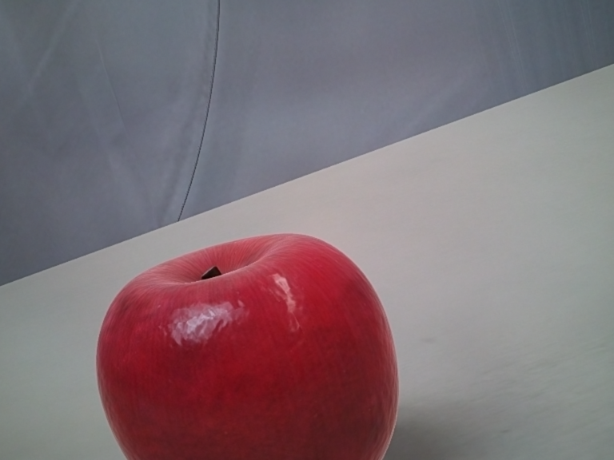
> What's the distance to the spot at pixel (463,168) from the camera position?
916 mm
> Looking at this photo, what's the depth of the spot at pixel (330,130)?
1055 mm
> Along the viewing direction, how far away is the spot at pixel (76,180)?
984 mm
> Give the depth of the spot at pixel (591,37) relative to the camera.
1135 mm
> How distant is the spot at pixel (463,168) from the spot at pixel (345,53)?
157 mm
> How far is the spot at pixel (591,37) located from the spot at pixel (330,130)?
164 mm
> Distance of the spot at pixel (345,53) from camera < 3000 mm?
Yes
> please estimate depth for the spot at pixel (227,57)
1019 mm
